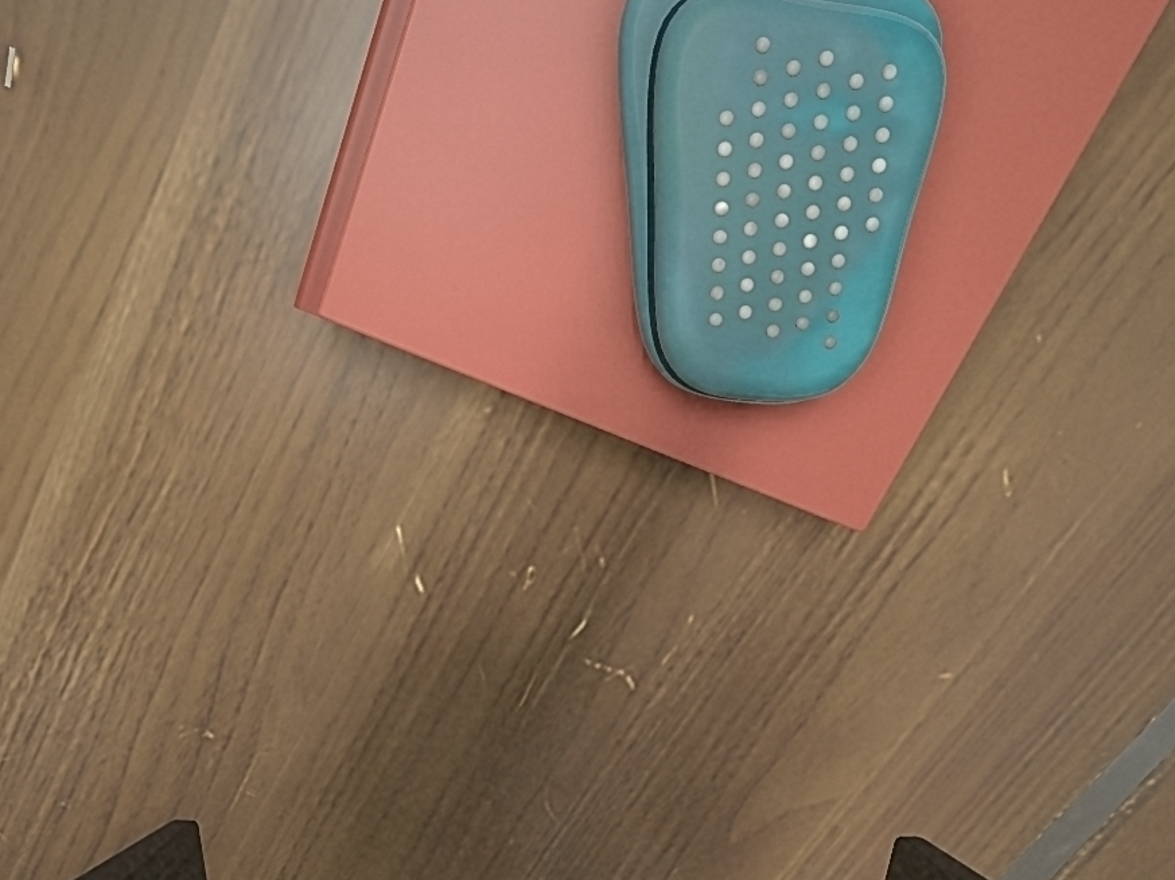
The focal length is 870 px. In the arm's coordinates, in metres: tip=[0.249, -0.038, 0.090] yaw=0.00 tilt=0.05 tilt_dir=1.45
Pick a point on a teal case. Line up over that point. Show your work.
Teal case: at (828, 143)
Spot straight below the gripper: (543, 482)
Offset right in the image ≈ 0.054 m
Offset up in the image ≈ 0.092 m
Image right, in the arm's axes = (cos(yaw), sin(yaw)) = (cos(0.00), sin(0.00)) = (1.000, 0.000)
Image up, in the arm's axes = (-sin(yaw), cos(yaw)) = (0.000, 1.000)
Move = offset right × image right + offset up × image up = 0.054 × (1.000, 0.000) + 0.092 × (0.000, 1.000) = (0.054, 0.092) m
New position = tip + move = (0.249, -0.038) + (0.054, 0.092) = (0.303, 0.054) m
Distance to move = √(0.054² + 0.092²) = 0.107 m
Already lined up (within 0.02 m)? 0.107 ≥ 0.02, so no
